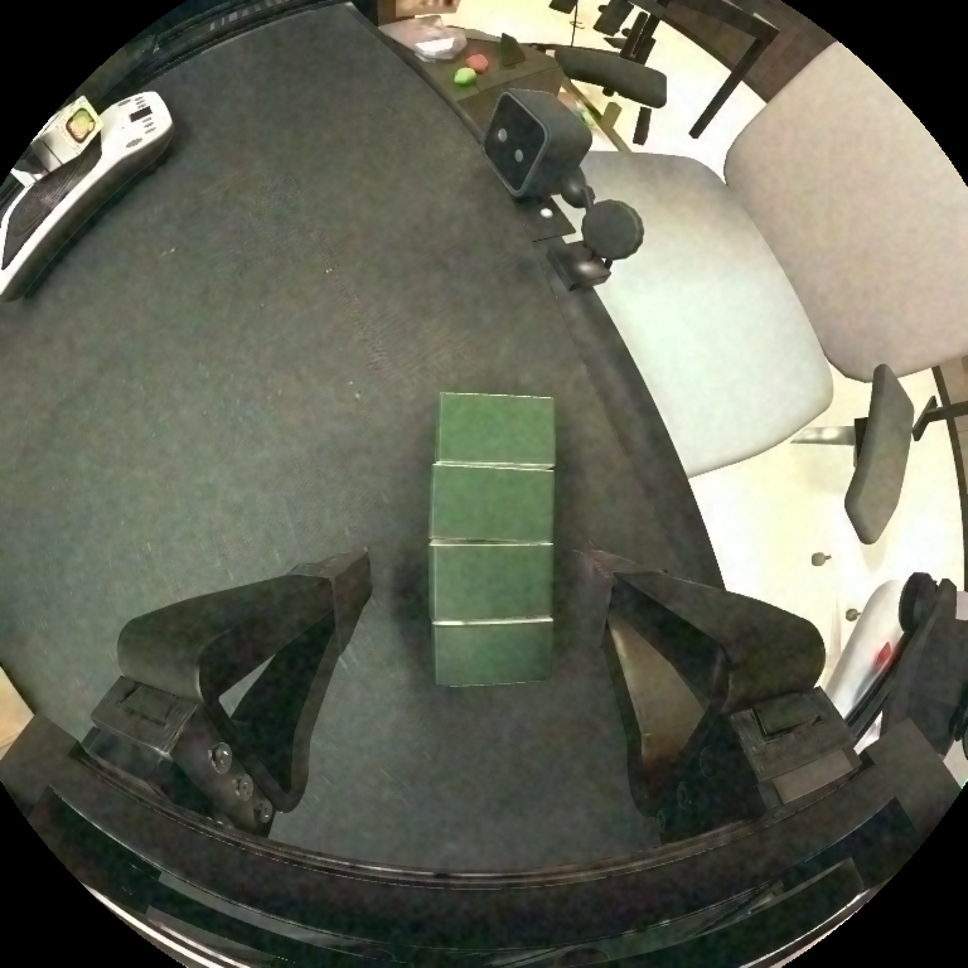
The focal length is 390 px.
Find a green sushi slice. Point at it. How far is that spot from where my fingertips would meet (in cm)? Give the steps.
Where the fingertips would meet: pixel (470, 561), depth ~ 12.3 cm
Green sushi slice: pixel (516, 512), depth ~ 11.1 cm
Forward = object depth - fingertip depth = 11.1 - 12.3 = -1.2 cm
Right of the fingertips ~ 1.4 cm
Down from the fingertips ~ -1.7 cm
Straight-line distance = sqrt(forward**2 + right**2 + down**2) = sqrt((-1.2)**2 + 1.4**2 + (-1.7)**2) = 2.5 cm
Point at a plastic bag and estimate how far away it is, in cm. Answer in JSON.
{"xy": [426, 49], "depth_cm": 35.2}
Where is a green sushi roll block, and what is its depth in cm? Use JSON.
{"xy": [502, 658], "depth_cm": 10.8}
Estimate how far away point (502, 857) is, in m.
0.14
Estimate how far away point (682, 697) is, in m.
0.07
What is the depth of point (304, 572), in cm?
9.4
